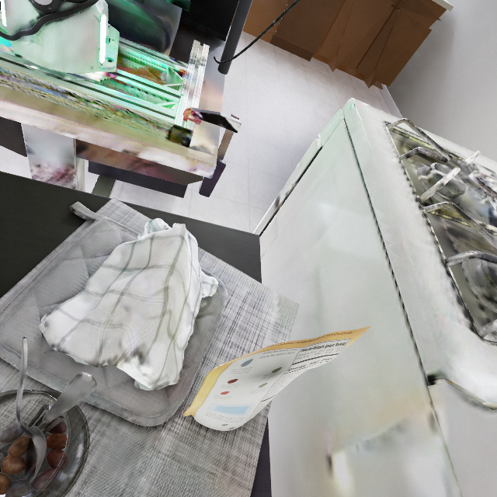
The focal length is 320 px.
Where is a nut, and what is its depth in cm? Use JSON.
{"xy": [14, 432], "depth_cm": 27.8}
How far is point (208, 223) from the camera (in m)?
0.522
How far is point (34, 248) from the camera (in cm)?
39.1
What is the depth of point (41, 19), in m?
0.474
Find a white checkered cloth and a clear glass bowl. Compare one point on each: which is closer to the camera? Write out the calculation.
White checkered cloth: pixel (144, 307), depth ≈ 31.2 cm
Clear glass bowl: pixel (71, 461), depth ≈ 22.9 cm
Comparison: 22.9 < 31.2
Answer: clear glass bowl
